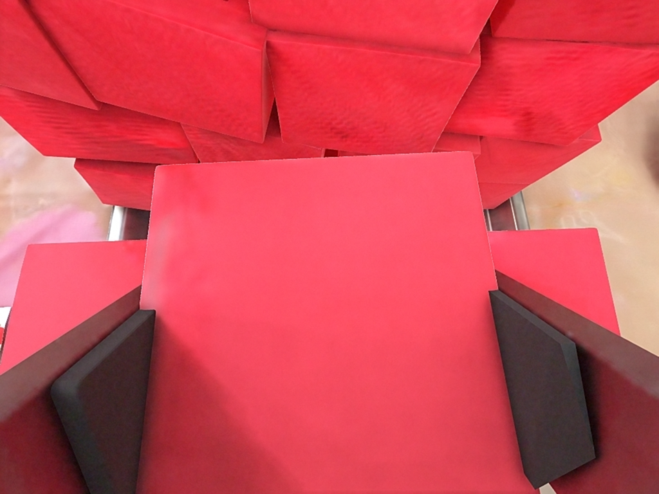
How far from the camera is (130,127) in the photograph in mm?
132

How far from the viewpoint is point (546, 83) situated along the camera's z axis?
99 mm

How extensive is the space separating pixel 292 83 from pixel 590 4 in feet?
0.286

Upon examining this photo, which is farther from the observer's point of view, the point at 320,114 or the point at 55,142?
the point at 55,142

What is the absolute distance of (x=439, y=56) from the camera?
8.3 cm

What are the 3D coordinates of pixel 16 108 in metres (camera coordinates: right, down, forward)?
(-0.132, -0.058, 0.116)

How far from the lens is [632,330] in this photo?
0.206m

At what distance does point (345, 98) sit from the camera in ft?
0.323

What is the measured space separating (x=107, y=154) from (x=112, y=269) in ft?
0.250

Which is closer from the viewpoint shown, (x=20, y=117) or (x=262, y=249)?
(x=262, y=249)

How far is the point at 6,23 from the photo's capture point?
0.080 metres

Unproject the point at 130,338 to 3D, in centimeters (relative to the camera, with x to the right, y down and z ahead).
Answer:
(-3.0, 1.4, 4.1)

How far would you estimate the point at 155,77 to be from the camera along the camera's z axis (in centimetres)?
9.4

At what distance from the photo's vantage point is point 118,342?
39mm

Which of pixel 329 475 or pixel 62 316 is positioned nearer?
pixel 329 475

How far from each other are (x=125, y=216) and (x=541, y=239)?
0.812 ft

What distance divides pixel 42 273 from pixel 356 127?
13.7 cm
